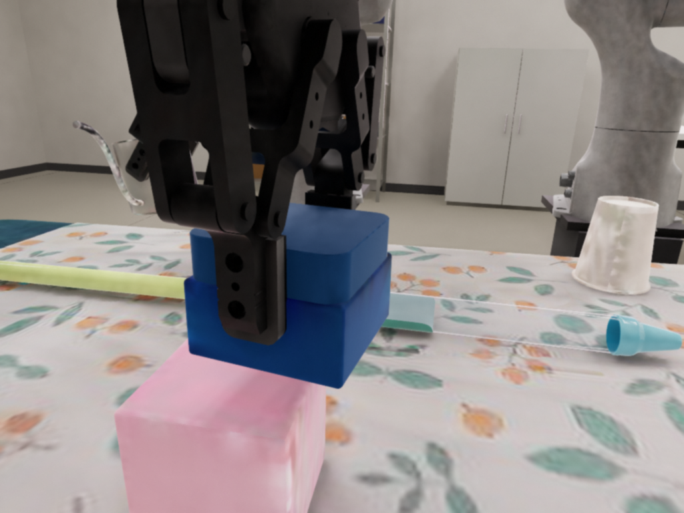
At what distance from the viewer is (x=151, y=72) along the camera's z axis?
0.11 m

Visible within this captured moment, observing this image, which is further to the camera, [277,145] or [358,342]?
[358,342]

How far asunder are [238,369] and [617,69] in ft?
2.30

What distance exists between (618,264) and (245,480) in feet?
1.45

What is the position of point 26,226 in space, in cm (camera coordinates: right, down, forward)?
(-43.9, -4.1, 66.4)

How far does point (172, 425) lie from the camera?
0.18 meters

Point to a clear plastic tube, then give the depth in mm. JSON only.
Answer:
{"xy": [452, 317], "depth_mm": 378}

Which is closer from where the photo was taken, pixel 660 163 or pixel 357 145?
pixel 357 145

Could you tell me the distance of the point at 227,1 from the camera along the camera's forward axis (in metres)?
0.10

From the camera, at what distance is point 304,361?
166mm

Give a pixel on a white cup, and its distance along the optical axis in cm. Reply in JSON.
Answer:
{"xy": [623, 224], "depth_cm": 47.2}

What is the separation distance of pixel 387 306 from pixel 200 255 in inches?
3.43

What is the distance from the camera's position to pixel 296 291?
0.16 meters

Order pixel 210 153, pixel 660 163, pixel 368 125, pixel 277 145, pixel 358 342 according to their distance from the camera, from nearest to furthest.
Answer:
pixel 210 153 < pixel 277 145 < pixel 358 342 < pixel 368 125 < pixel 660 163

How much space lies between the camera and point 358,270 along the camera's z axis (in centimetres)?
16.6

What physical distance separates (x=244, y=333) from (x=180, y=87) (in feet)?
0.27

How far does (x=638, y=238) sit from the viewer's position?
1.547 feet

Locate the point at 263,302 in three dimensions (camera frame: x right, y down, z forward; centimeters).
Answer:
(-2.5, 1.5, 15.4)

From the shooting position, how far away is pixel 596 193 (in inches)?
28.18
